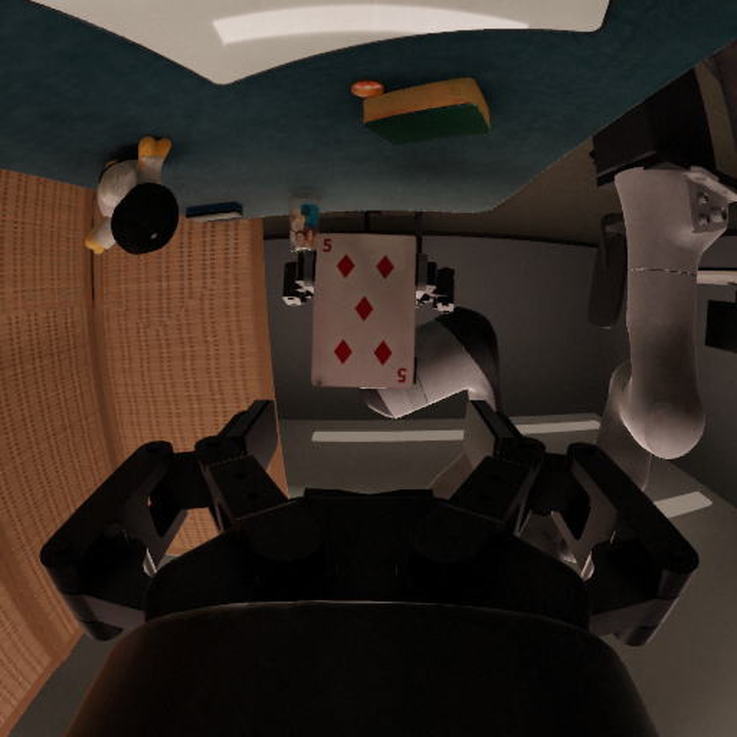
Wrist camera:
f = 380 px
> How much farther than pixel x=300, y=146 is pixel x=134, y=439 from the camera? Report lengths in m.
0.526 meters behind.
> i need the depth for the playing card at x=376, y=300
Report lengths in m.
Maybe 0.206 meters.
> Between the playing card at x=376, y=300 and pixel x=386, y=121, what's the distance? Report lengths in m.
Around 0.215 meters, point to point.
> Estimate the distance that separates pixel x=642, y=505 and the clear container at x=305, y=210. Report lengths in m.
My estimate is 0.684 meters.
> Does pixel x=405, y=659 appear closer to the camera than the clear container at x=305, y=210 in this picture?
yep
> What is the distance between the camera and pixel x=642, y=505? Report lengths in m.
Somewhere near 0.070 meters.
